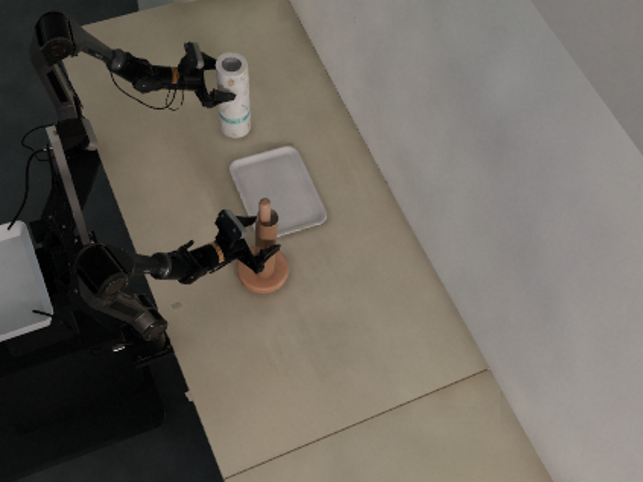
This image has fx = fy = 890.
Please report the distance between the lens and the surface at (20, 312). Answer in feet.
7.1ft

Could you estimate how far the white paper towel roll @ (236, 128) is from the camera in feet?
7.9ft

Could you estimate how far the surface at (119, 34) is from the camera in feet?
8.6ft

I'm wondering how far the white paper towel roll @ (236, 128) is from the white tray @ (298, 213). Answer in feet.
1.0ft

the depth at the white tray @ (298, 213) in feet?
7.7ft

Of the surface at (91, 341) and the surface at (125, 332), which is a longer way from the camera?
The surface at (91, 341)

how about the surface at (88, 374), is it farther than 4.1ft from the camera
Yes

